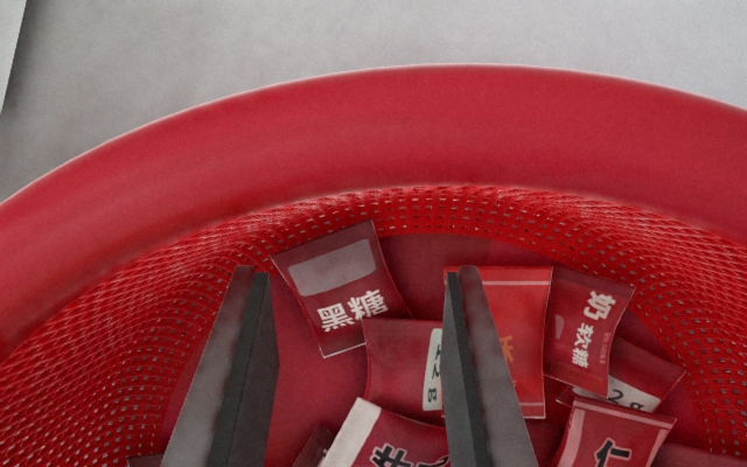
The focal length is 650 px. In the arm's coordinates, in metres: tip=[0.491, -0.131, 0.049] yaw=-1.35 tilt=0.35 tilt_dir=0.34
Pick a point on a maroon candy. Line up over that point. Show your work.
Maroon candy: pixel (361, 276)
Going straight down, the gripper lands at: (375, 219)
Offset right in the picture ~ -0.004 m
Offset up in the picture ~ -0.019 m
Picture right, in the arm's axes = (cos(yaw), sin(yaw)) = (cos(-1.35), sin(-1.35)) = (0.219, -0.976)
Picture up, in the arm's axes = (-sin(yaw), cos(yaw)) = (0.976, 0.219)
Move = offset right * picture right + offset up * picture up = -0.004 * (0.219, -0.976) + (-0.019) * (0.976, 0.219) = (-0.019, 0.000) m
New position = tip + move = (0.491, -0.131) + (-0.019, 0.000) = (0.472, -0.131) m
Length of the move = sqrt((-0.019)**2 + 0.000**2) = 0.019 m
Lined up before the move (within 0.02 m)? 0.019 < 0.02, so yes
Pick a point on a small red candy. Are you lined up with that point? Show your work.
Small red candy: pixel (591, 315)
Going straight down, the gripper lands at: (375, 219)
Offset right in the picture ~ 0.079 m
Offset up in the picture ~ -0.032 m
Picture right, in the arm's axes = (cos(yaw), sin(yaw)) = (cos(-1.35), sin(-1.35)) = (0.219, -0.976)
Picture up, in the arm's axes = (-sin(yaw), cos(yaw)) = (0.976, 0.219)
Move = offset right * picture right + offset up * picture up = 0.079 * (0.219, -0.976) + (-0.032) * (0.976, 0.219) = (-0.014, -0.084) m
New position = tip + move = (0.491, -0.131) + (-0.014, -0.084) = (0.477, -0.215) m
Length of the move = sqrt((-0.014)**2 + (-0.084)**2) = 0.085 m
Lined up (within 0.02 m)? 0.085 >= 0.02, so no
